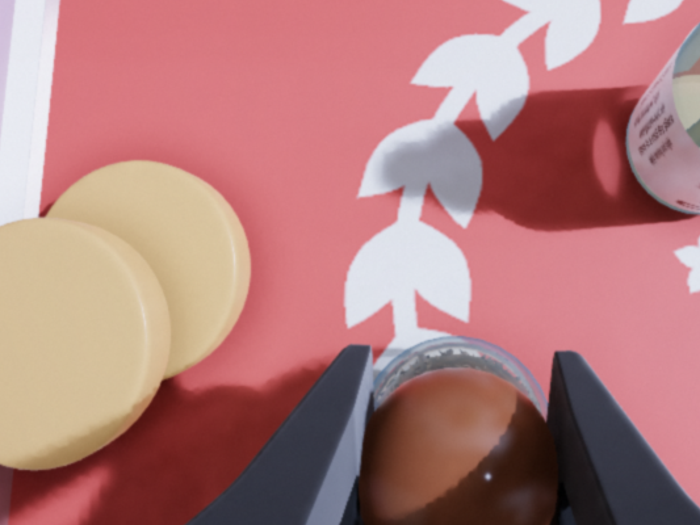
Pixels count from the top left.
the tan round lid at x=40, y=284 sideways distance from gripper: Left by 66 mm
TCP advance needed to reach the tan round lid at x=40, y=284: 28 mm
